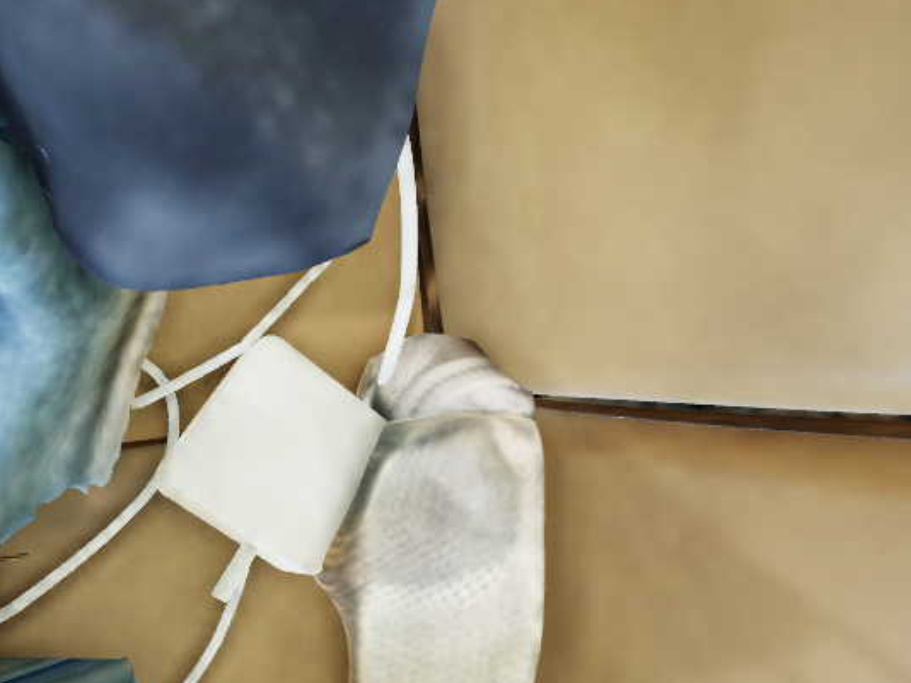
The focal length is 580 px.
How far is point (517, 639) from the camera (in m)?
0.231
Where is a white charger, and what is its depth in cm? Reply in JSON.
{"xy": [260, 492], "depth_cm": 21.6}
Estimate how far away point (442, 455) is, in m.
0.210
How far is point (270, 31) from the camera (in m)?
0.091
